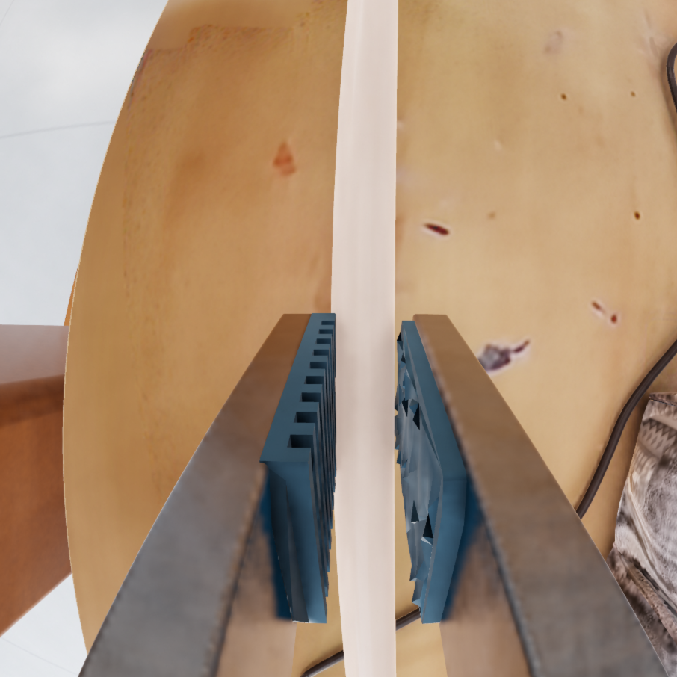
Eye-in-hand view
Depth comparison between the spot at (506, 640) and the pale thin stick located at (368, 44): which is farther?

The pale thin stick located at (368, 44).

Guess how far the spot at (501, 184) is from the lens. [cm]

13.0 centimeters.

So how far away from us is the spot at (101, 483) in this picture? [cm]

13.7 centimeters.

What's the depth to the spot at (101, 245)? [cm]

13.6 centimeters.

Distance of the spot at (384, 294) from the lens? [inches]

2.7 inches.

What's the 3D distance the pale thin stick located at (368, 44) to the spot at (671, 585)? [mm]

154 millimeters.

